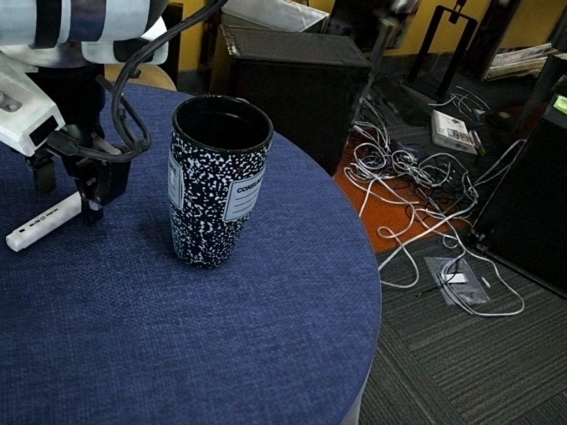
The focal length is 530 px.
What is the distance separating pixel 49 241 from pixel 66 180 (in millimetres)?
95

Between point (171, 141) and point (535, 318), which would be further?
point (535, 318)

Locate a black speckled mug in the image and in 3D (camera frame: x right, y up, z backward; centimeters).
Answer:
(209,201), at (-6.4, 1.0, -46.1)

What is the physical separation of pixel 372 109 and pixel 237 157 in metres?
1.975

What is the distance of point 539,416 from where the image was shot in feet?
4.547

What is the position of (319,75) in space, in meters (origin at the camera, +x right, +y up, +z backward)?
(0.109, 0.412, -1.609)

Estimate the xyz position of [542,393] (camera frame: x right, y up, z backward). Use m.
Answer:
(0.699, -0.488, -1.443)

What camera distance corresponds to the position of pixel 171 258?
1.773 feet

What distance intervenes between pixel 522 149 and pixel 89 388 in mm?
1475

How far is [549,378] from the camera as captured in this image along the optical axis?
58.53 inches

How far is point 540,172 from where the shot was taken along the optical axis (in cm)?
158.3

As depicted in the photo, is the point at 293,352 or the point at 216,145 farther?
the point at 216,145

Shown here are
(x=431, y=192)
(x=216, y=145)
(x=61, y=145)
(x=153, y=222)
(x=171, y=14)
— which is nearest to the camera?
(x=61, y=145)

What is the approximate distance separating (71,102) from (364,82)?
53.15 inches

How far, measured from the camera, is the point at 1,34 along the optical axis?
28.8cm

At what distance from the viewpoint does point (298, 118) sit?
66.86 inches

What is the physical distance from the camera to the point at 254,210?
0.620 m

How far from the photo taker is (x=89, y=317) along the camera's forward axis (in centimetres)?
47.0

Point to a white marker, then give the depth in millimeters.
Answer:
(53, 222), 525 millimeters
